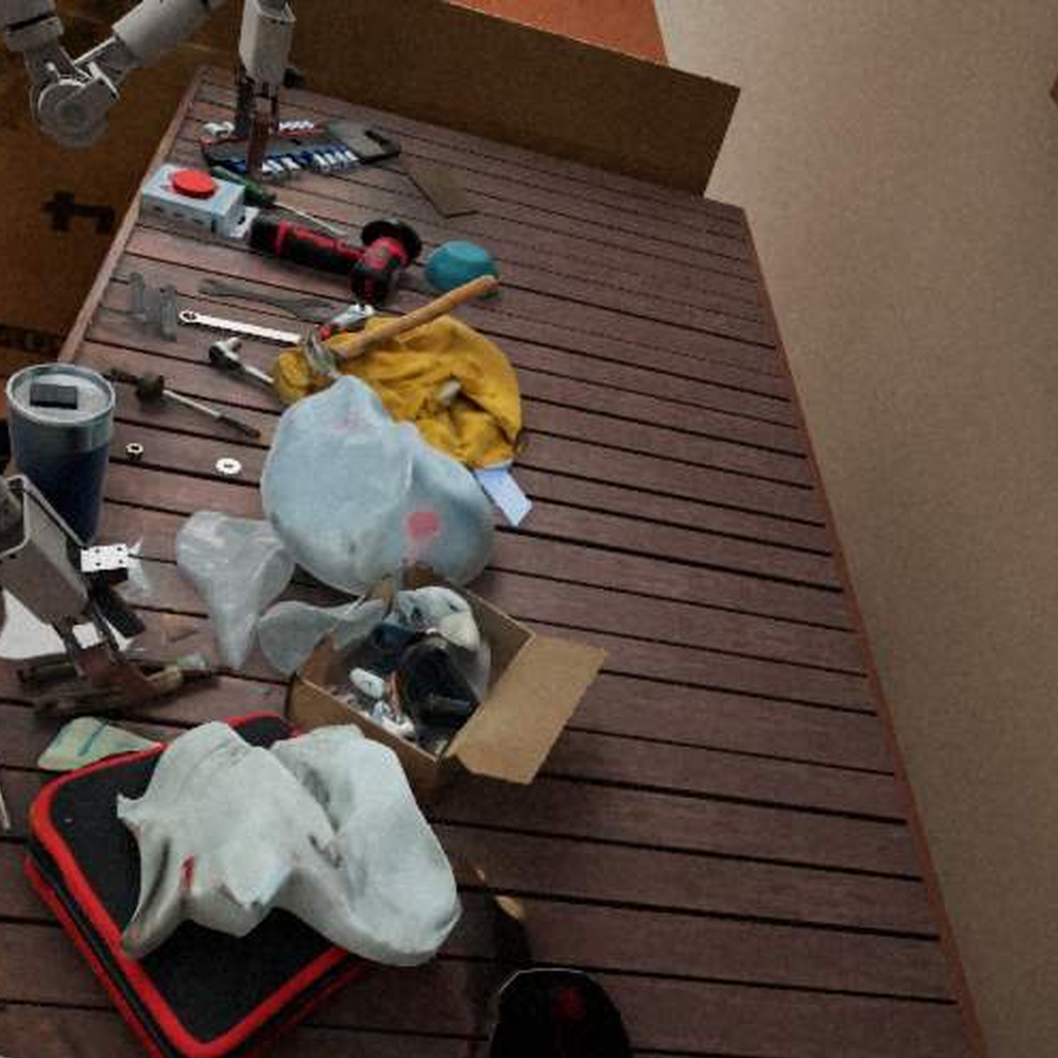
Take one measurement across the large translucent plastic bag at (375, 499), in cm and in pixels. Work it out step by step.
True span: about 16.8 cm
Opposite edges: (313, 573), (425, 441)
Apparent span = sqrt((425 - 313)^2 + (573 - 441)^2) = 173 px
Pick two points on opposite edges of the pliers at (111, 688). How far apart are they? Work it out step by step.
True span: about 15.1 cm
Opposite edges: (34, 712), (208, 659)
Apparent span = sqrt((208 - 34)^2 + (712 - 659)^2) = 182 px
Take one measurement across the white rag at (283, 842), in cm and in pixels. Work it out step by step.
True span: about 22.0 cm
Opposite edges: (136, 839), (441, 846)
Apparent span = sqrt((441 - 136)^2 + (846 - 839)^2) = 305 px
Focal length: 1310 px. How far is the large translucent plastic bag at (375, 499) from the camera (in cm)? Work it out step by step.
Depth = focal length * true span / apparent span = 1310 * 16.8 / 173 = 127.2 cm
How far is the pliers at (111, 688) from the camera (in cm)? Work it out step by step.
Depth = focal length * true span / apparent span = 1310 * 15.1 / 182 = 108.7 cm
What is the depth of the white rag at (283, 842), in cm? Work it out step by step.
Depth = focal length * true span / apparent span = 1310 * 22.0 / 305 = 94.5 cm
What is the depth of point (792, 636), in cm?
151.6
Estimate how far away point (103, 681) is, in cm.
116.2
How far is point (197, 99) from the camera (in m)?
2.04
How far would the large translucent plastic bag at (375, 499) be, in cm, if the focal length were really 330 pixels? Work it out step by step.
Depth = focal length * true span / apparent span = 330 * 16.8 / 173 = 32.0 cm
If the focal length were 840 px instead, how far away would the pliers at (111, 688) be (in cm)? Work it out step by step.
Depth = focal length * true span / apparent span = 840 * 15.1 / 182 = 69.7 cm
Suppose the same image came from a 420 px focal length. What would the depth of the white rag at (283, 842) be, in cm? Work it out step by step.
Depth = focal length * true span / apparent span = 420 * 22.0 / 305 = 30.3 cm
